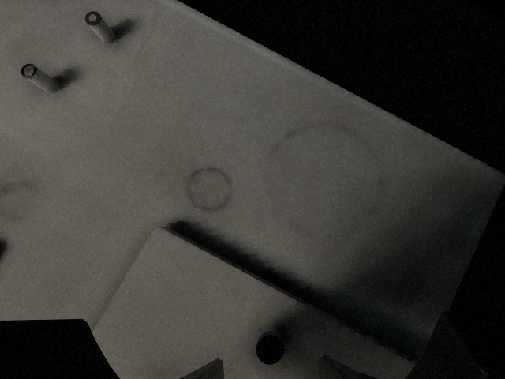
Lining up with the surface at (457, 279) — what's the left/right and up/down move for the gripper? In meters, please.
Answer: right: 0.098, up: 0.001
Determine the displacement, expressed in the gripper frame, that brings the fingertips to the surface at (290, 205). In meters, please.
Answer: right: 0.011, up: 0.037, forward: 0.069
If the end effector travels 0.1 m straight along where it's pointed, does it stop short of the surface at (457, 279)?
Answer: no
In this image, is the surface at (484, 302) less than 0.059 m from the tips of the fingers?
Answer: no
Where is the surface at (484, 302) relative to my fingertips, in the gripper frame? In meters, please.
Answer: right: 0.116, down: 0.014, forward: 0.046
